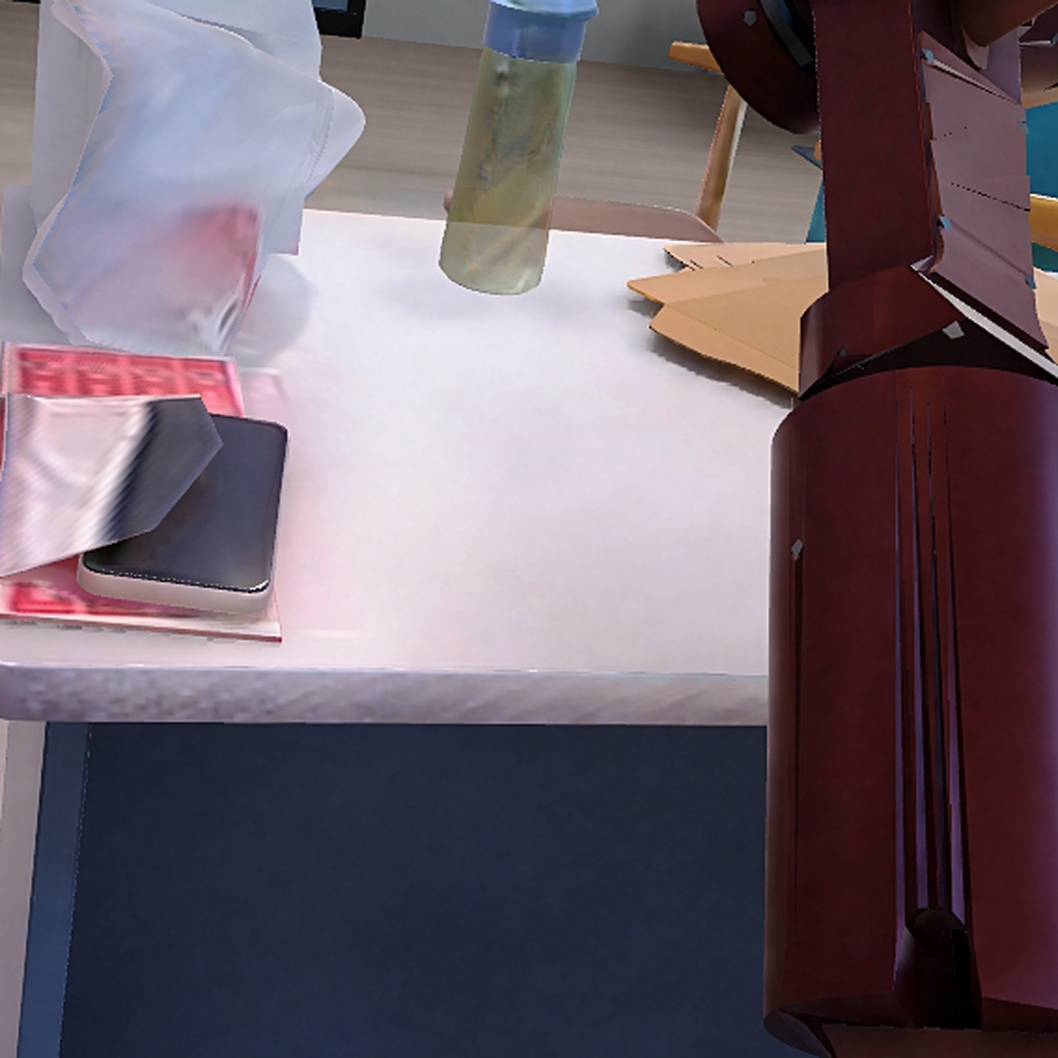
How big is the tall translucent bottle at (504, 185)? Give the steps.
True size ≈ 14.8 cm
Endpoints: (486, 292), (526, 60)
Size in pixels = √((526 − 486)² + (292 − 60)²) = 235 px
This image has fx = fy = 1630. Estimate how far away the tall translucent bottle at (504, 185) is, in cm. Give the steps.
Depth = focal length × true size / size in pixels = 1630 × 14.8 / 235 = 102.7 cm
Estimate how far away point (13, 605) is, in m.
0.619
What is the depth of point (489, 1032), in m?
1.407
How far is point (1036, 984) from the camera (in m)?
0.223
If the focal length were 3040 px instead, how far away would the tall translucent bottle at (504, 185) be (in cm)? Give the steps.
Depth = focal length × true size / size in pixels = 3040 × 14.8 / 235 = 191.5 cm
